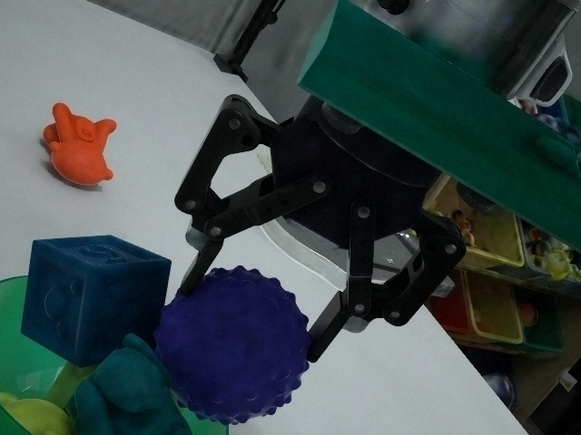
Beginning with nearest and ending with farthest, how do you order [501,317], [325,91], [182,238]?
[325,91] → [182,238] → [501,317]

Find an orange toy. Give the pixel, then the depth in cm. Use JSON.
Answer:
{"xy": [83, 161], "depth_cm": 72.9}

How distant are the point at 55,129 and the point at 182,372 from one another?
17.45 inches

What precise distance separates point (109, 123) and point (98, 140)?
2.4 centimetres

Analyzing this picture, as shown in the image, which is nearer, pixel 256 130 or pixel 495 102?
pixel 495 102

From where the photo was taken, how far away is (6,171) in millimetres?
700

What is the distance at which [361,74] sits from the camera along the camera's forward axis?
10.48 inches

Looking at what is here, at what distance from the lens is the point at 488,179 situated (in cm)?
28.3

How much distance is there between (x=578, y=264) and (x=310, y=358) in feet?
5.95

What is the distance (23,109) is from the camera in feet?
2.70

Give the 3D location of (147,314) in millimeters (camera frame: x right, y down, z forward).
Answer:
(-79, 53, 432)

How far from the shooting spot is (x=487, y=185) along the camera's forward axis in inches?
11.22

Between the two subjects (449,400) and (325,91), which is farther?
(449,400)

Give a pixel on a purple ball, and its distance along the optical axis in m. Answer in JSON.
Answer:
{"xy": [249, 331], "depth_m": 0.391}

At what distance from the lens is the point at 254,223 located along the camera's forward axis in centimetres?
38.4

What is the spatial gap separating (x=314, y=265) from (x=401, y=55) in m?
0.59

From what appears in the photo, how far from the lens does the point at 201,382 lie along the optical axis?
1.292 ft

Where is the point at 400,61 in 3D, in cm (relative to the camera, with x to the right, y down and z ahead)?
(4.0, -5.6, 28.0)

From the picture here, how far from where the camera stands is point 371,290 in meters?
0.41
